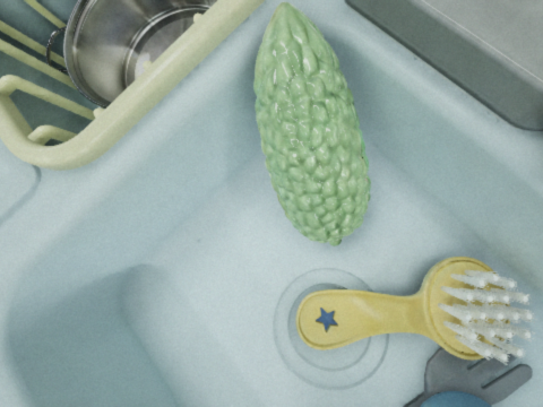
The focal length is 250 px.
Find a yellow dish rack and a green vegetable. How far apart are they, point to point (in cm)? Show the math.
Yellow dish rack: pixel (158, 71), depth ≈ 8.5 cm
Green vegetable: pixel (311, 94), depth ≈ 8.1 cm
Gap across the image ≈ 5.4 cm
Depth gap = 8.5 - 8.1 = 0.4 cm
Distance = sqrt(gap across the image^2 + depth gap^2) = sqrt(5.4^2 + 0.4^2) = 5.4 cm
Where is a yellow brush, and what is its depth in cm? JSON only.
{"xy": [466, 293], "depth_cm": 9.1}
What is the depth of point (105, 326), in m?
0.12
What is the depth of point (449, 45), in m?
0.07
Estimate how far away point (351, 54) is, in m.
0.09
